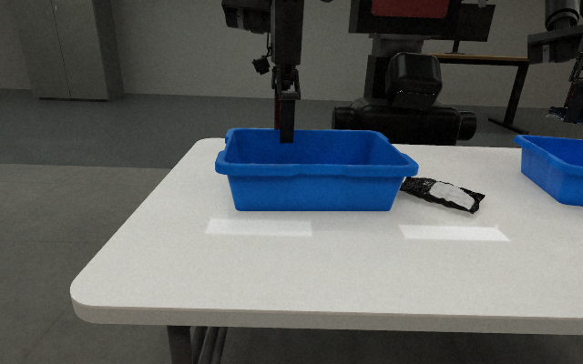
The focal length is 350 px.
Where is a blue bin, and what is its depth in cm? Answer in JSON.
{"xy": [301, 165], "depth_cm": 51.6}
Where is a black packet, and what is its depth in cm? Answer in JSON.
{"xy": [416, 185], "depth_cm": 62.9}
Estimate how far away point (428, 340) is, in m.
1.04
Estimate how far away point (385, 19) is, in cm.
108.1
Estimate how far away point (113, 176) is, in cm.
212.4
